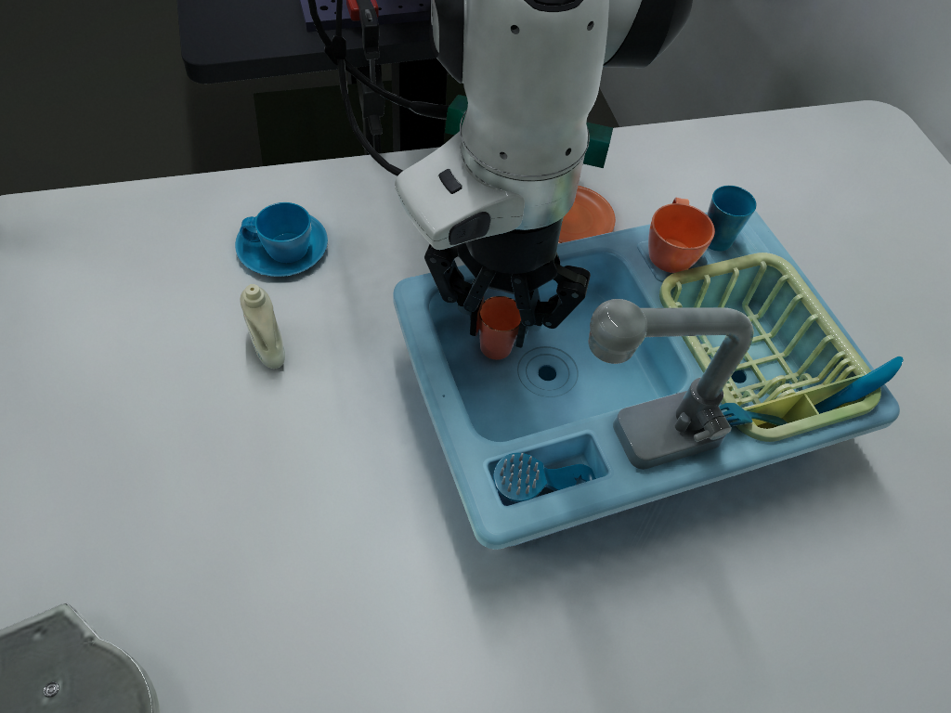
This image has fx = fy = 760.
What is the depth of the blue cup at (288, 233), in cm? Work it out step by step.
Physical size ≈ 6.2 cm
Edge pixels: (259, 213), (308, 247)
Size in pixels = √((308 − 259)² + (247 − 213)²) = 60 px
Depth = focal length × physical size ÷ size in pixels = 760 × 6.2 ÷ 60 = 78.5 cm
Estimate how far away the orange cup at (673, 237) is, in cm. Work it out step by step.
Physical size ≈ 6.5 cm
Edge pixels: (651, 260), (701, 210)
Size in pixels = √((701 − 651)² + (260 − 210)²) = 71 px
Depth = focal length × physical size ÷ size in pixels = 760 × 6.5 ÷ 71 = 69.6 cm
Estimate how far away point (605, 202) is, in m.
0.905
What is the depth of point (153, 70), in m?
2.037
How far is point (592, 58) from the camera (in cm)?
44.1
